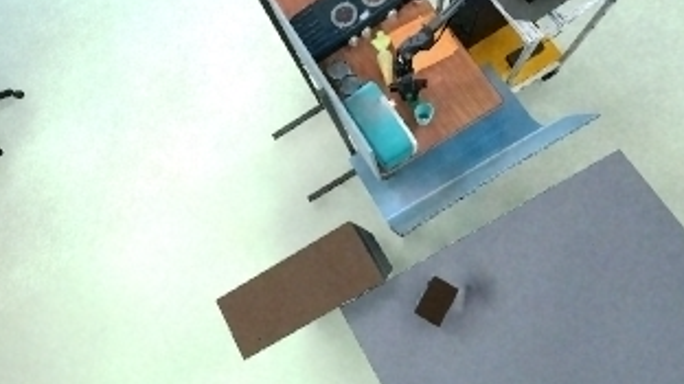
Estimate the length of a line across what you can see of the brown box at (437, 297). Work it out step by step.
Real span ~ 11.0 cm
Edges: (425, 319), (446, 281)
Span in pixels = sqrt((446 - 425)**2 + (319 - 281)**2) = 43 px
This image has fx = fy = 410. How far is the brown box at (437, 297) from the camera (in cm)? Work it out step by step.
Distance from the camera = focal length * real span / span in pixels = 410 * 11.0 / 43 = 104.9 cm
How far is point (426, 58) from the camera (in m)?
1.251
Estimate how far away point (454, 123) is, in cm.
120.7
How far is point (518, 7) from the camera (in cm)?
119.5
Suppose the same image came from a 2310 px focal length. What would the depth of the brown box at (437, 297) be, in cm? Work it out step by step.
Distance from the camera = focal length * real span / span in pixels = 2310 * 11.0 / 43 = 590.9 cm
